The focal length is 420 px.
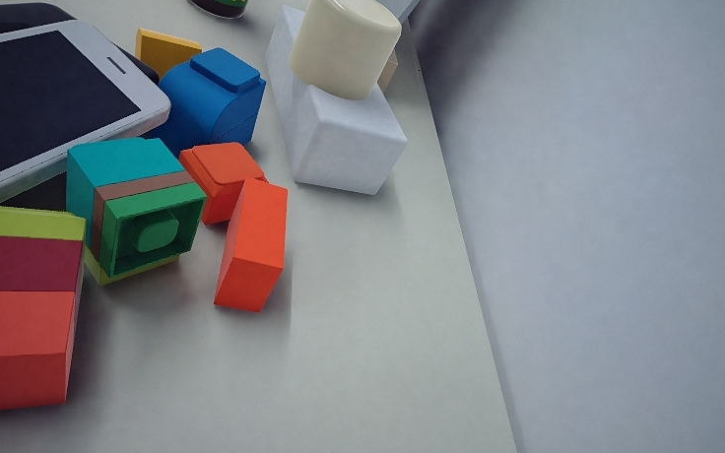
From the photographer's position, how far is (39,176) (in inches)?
5.86

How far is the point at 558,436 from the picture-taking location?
0.646 ft

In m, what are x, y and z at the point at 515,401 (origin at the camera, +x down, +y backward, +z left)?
(0.095, -0.229, -0.083)

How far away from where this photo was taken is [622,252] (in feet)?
0.653

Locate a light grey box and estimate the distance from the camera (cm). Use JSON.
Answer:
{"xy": [352, 155], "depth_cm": 24.8}

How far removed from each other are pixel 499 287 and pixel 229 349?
0.589 feet

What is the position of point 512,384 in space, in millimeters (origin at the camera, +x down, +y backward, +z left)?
(88, -235, -84)

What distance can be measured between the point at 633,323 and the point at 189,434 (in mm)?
181

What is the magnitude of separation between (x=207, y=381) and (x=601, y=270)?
0.185 m

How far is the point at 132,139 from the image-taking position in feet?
0.524

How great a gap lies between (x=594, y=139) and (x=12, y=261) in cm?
26.9

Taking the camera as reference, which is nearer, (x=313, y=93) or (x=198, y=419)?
(x=198, y=419)

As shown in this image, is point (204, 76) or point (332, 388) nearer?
point (332, 388)

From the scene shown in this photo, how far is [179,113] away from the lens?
0.208 metres

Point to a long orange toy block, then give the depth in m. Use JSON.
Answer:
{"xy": [248, 251], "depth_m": 0.159}

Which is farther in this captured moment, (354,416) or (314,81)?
(314,81)

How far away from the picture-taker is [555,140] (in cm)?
27.4

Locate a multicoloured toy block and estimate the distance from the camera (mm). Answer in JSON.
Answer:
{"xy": [141, 183], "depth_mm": 144}

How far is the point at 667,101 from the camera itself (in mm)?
205

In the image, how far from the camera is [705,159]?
17.7cm
